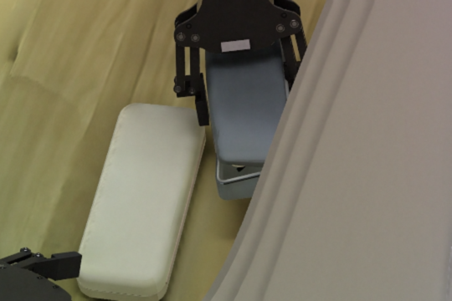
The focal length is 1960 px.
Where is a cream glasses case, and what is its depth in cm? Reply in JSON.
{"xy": [131, 175], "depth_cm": 143.9}
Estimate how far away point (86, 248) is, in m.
1.40
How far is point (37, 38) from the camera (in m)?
1.58
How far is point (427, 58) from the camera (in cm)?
67.7
